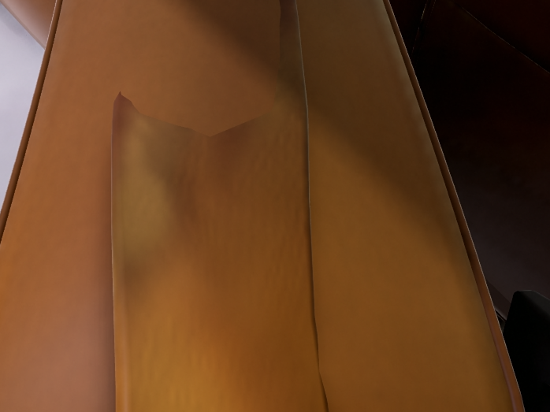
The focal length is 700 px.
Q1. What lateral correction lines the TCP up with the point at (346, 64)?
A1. right 2.1cm

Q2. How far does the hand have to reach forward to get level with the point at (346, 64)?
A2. 2.9cm

